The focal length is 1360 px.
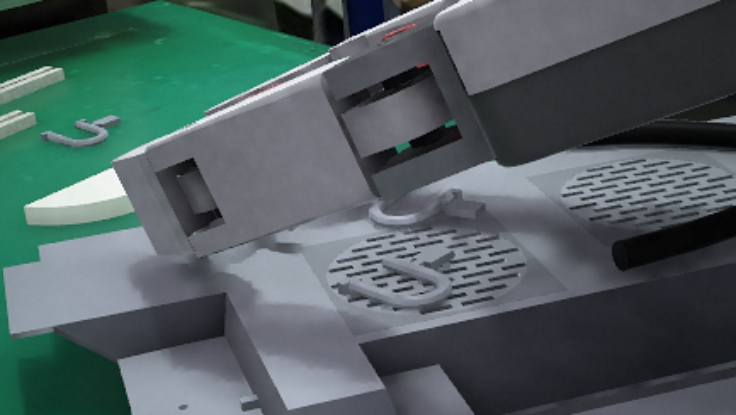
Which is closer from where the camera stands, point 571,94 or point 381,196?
point 571,94

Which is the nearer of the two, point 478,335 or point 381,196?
point 381,196

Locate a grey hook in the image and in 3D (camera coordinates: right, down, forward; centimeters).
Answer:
(456,201), at (3.2, -0.2, 48.7)

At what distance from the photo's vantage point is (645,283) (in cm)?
42.6

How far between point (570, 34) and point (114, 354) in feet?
0.658

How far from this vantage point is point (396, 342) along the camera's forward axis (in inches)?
16.04

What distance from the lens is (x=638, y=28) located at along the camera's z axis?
0.975ft

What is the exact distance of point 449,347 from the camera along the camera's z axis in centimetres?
41.3

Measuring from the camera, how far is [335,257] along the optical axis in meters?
0.461

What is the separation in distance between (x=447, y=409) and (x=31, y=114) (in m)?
0.415

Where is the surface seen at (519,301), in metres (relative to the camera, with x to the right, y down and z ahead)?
(0.047, 0.029, 0.420)

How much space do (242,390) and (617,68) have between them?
0.546 ft

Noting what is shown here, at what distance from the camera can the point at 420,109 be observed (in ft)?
1.138

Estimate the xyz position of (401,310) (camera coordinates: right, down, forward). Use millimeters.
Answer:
(11, 32, 422)

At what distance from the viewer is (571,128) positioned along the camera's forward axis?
1.031ft

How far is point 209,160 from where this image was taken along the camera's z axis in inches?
15.26

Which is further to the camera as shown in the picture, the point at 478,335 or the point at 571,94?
the point at 478,335

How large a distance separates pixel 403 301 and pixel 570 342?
0.176 feet
